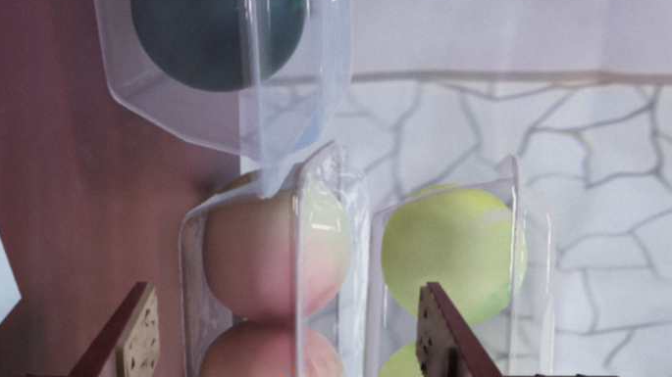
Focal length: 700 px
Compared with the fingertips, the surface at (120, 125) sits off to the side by 62 mm to the left.
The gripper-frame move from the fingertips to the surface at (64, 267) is 71 mm to the left, 8 mm up and 22 mm forward.
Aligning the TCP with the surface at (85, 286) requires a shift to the left.
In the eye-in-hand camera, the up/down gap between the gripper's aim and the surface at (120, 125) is 46 mm up.
